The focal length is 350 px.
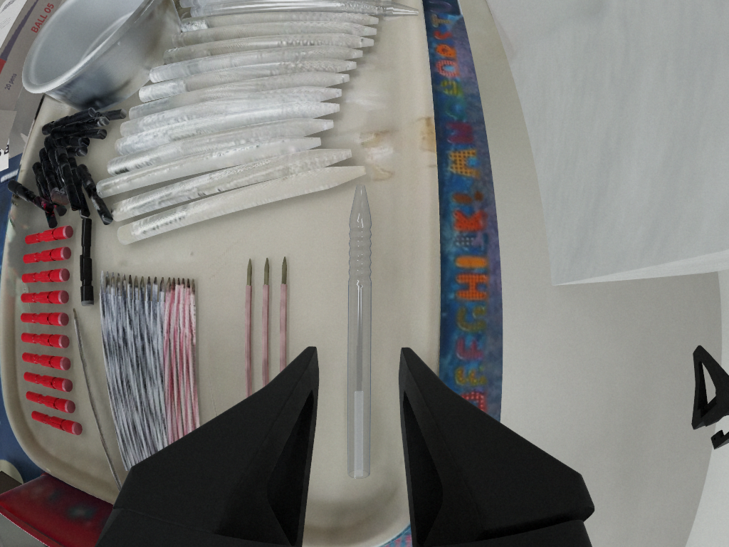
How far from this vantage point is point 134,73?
0.147 metres

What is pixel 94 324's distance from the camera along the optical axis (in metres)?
0.144

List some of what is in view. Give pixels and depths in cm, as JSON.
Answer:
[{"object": "clear tube", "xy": [359, 325], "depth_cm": 13.6}, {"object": "pen barrel", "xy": [218, 202], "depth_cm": 14.2}, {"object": "pink stick", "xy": [265, 330], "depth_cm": 14.2}]

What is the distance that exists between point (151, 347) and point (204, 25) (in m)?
0.190

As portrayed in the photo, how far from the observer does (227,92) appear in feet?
0.493

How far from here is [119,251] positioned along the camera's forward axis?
0.149 metres

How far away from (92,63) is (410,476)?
231 millimetres

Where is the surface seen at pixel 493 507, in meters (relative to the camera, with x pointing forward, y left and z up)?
(0.037, -0.017, -0.031)

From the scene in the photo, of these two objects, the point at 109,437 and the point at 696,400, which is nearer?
the point at 109,437

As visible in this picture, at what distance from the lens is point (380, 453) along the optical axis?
13.8 centimetres

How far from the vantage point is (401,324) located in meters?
0.141

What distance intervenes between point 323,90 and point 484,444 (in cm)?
15.8

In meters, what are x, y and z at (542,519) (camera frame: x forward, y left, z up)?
(0.034, -0.024, -0.033)

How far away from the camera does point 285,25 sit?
155mm

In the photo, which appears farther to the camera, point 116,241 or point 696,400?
point 696,400

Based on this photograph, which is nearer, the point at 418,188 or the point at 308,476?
the point at 308,476

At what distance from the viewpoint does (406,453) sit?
9.4 cm

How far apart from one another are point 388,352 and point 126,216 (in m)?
0.145
